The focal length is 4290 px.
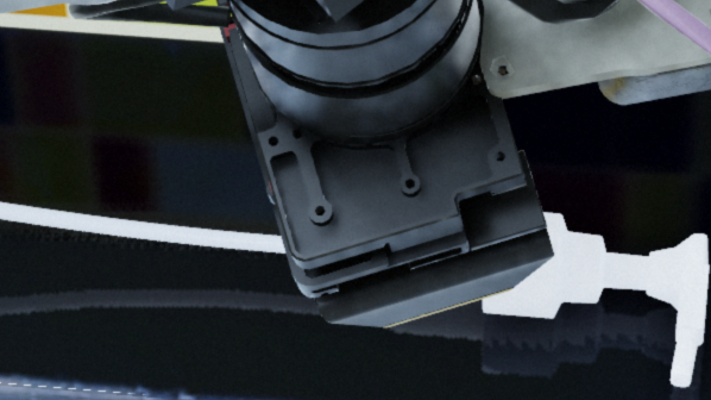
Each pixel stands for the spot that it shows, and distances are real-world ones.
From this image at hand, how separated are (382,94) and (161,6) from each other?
61mm

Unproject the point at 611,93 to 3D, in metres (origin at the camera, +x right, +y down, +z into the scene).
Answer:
(0.063, -0.026, 1.061)

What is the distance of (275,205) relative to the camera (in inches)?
41.44

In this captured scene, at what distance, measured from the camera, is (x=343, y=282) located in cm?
106.5

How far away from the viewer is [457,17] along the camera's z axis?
981 millimetres

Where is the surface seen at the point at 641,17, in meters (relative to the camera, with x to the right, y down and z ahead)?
(0.069, -0.044, 1.039)

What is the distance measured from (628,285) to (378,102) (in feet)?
0.714

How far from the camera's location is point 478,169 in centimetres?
103.8

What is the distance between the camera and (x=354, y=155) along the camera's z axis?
40.98 inches

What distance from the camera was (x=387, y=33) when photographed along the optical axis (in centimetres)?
94.8

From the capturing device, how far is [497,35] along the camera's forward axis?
103.7 centimetres

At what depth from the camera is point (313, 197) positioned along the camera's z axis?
103.5 centimetres

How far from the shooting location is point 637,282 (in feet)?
3.938

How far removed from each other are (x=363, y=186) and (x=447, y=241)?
0.089ft

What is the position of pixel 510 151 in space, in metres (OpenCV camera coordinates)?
(0.037, -0.012, 1.034)
